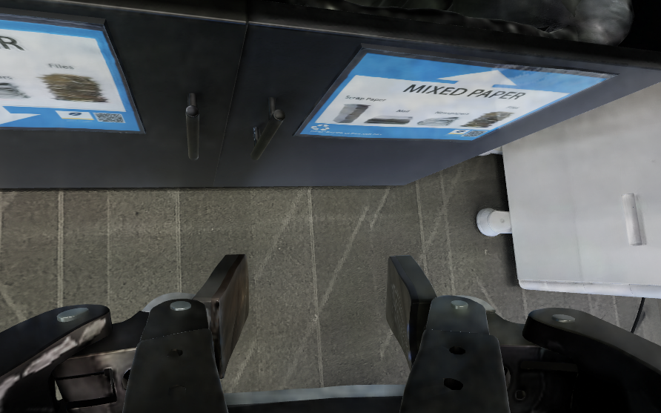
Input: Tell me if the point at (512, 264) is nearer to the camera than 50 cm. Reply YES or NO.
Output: NO
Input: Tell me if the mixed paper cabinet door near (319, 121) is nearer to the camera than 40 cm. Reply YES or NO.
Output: NO
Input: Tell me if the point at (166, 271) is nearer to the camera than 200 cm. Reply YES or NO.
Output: YES
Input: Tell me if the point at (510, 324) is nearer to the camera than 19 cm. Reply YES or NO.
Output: YES
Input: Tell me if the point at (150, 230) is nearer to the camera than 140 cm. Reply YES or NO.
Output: YES
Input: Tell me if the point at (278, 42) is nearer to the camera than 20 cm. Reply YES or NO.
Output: NO
